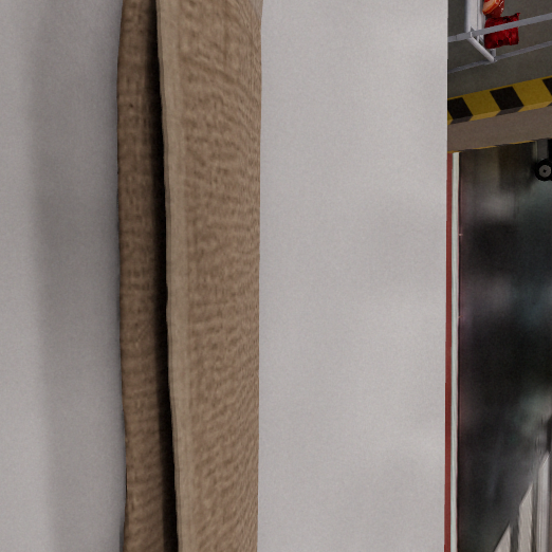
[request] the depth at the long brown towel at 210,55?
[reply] 222 mm.
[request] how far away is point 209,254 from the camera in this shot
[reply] 223 mm.
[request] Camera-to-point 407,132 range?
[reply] 475 mm.
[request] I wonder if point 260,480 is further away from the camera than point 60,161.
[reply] Yes.
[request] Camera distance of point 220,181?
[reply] 228 mm.
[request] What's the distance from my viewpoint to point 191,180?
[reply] 213 mm.
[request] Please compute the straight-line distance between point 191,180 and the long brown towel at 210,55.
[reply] 58 mm.
